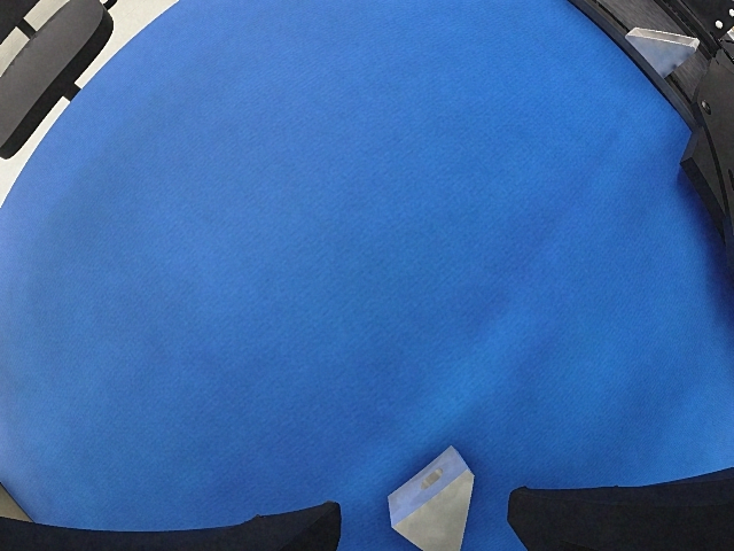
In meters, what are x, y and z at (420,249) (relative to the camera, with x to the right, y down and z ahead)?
(0.017, -0.008, 0.104)

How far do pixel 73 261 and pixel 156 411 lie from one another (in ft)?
0.24

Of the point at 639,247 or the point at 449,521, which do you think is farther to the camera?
the point at 639,247

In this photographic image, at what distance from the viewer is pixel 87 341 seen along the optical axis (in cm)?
9.9

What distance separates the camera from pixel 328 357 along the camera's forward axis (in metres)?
0.10

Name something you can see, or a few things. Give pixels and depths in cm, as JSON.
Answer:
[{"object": "triangular block", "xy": [423, 511], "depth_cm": 7.7}]

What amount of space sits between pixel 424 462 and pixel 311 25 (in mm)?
177

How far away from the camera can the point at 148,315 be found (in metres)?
0.10

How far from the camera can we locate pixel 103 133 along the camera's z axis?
0.359 ft

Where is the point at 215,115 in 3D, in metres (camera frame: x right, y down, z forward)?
(-0.059, -0.062, 0.109)

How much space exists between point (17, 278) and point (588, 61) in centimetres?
31.0

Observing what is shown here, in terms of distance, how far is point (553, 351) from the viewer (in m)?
0.10

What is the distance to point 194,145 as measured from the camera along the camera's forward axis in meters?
0.11

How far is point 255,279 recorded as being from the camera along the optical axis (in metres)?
0.10

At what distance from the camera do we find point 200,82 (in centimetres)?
11.1

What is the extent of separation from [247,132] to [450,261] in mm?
85

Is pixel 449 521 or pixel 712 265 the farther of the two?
pixel 712 265
